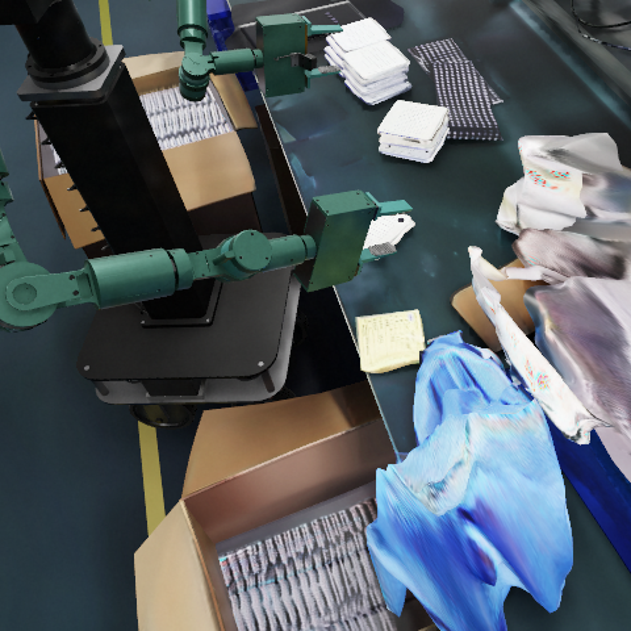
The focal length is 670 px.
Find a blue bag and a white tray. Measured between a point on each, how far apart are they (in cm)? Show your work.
Blue bag: at (477, 427), depth ≈ 78.7 cm
White tray: at (420, 125), depth ≈ 135.3 cm
Gap in the image plane ≈ 51.6 cm
Depth gap = 135.3 − 78.7 = 56.6 cm
Total distance = √(gap in the image plane² + depth gap²) = √(51.6² + 56.6²) = 76.6 cm
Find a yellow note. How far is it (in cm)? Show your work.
Position in the image: (379, 354)
Edges: (359, 346), (424, 337)
Size in pixels = √((424 − 359)² + (346 − 337)²) = 66 px
Real size ≈ 10.6 cm
Depth = focal length × real size / size in pixels = 670 × 10.6 / 66 = 107.6 cm
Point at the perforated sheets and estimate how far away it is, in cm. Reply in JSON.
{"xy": [471, 88], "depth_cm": 153.2}
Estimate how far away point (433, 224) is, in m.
1.262
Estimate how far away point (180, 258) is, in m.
0.828
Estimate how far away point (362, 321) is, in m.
1.115
